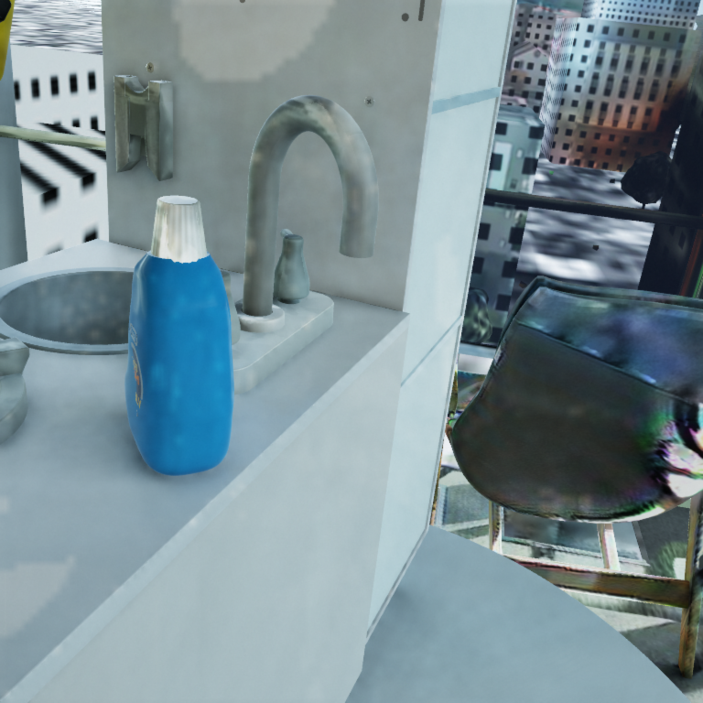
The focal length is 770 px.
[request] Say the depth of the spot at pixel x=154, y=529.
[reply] 0.331 m
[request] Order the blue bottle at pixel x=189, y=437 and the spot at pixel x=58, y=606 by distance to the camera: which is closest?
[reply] the spot at pixel x=58, y=606
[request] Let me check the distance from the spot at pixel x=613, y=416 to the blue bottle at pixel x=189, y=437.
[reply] 1.360 m
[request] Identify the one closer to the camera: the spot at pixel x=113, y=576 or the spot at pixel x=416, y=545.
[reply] the spot at pixel x=113, y=576
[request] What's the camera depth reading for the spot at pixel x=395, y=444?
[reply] 0.717 m
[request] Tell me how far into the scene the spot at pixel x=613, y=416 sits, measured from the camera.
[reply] 1.565 m
